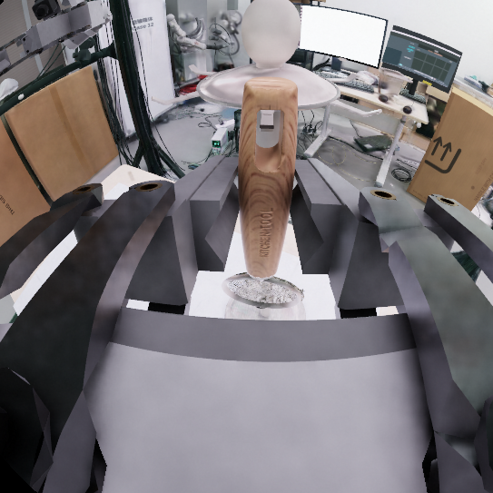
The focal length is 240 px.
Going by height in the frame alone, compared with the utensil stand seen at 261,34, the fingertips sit lower.
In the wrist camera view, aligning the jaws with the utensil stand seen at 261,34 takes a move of 0.2 cm to the left and 7.2 cm up.
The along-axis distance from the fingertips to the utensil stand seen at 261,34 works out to 1.6 cm.
